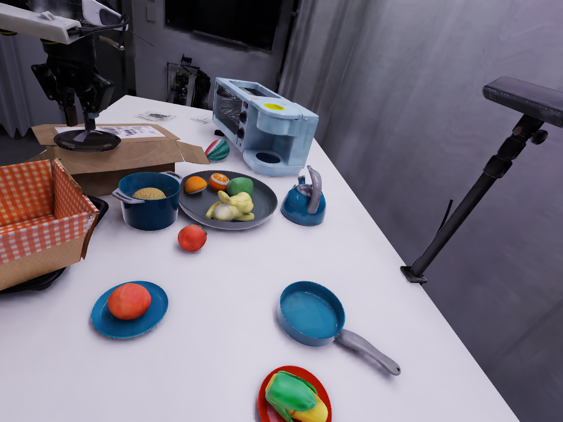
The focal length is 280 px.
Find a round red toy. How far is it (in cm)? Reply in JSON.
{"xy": [193, 239], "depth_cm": 52.2}
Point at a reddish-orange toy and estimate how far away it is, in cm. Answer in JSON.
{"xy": [137, 301], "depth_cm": 38.6}
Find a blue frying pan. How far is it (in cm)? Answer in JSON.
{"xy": [319, 314], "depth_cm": 48.5}
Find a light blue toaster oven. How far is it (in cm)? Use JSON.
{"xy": [255, 126], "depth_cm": 91.5}
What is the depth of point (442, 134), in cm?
115.6
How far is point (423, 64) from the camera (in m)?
1.25
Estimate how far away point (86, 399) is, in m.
0.32
